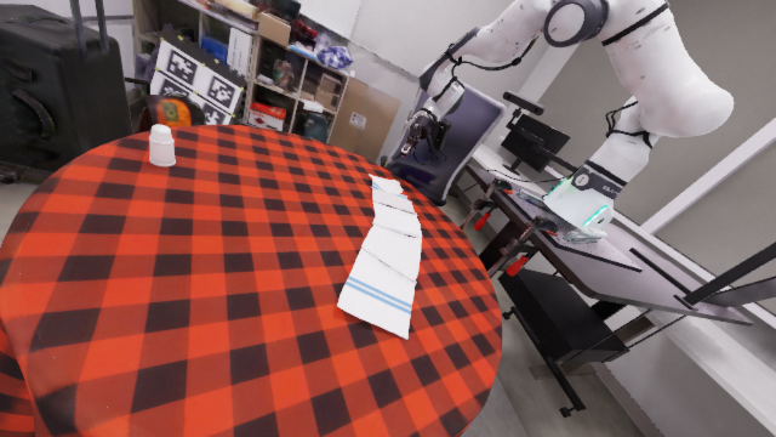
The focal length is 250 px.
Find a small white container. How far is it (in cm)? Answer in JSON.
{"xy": [163, 148], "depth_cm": 48.2}
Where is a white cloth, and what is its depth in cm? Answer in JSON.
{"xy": [377, 270], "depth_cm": 50.8}
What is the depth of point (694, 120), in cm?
52.7
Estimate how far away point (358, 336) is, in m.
0.398
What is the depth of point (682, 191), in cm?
160.1
